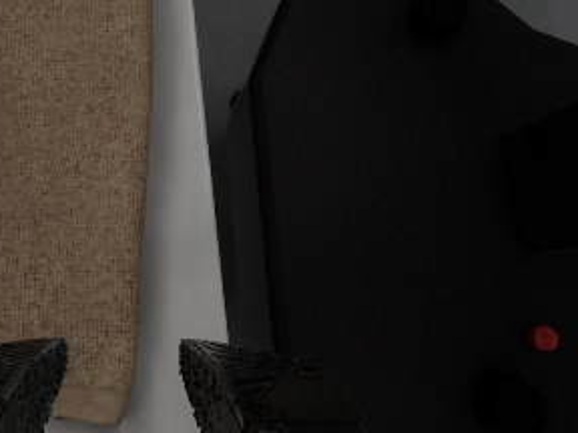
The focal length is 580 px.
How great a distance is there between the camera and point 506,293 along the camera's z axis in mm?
790

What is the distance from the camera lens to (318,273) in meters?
0.736

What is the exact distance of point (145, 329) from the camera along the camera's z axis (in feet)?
0.761

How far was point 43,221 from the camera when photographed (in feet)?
0.714

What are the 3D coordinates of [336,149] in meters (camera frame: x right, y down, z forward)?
(0.047, -0.086, 0.767)

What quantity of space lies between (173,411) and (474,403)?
58.5cm

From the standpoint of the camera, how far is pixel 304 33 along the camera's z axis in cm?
78.3

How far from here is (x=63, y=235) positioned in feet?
0.719

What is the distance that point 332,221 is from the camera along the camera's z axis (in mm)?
751

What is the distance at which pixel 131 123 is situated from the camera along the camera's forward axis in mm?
227

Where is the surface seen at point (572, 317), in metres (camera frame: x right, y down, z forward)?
(0.304, 0.110, 0.805)

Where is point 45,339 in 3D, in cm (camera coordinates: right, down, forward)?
(-7.4, 3.8, 16.7)

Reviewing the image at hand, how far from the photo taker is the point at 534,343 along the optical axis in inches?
30.23
